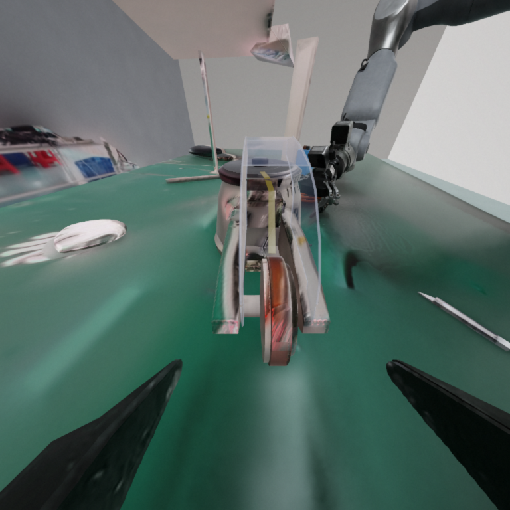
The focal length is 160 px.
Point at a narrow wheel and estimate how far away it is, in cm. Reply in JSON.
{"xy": [280, 325], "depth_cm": 9.7}
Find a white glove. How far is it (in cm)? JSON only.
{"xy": [81, 235], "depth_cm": 31.2}
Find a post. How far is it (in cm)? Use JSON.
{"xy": [304, 73], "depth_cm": 50.6}
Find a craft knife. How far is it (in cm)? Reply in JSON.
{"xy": [461, 316], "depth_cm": 20.1}
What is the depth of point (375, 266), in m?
0.28
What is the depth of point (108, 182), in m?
0.66
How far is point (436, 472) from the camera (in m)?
0.12
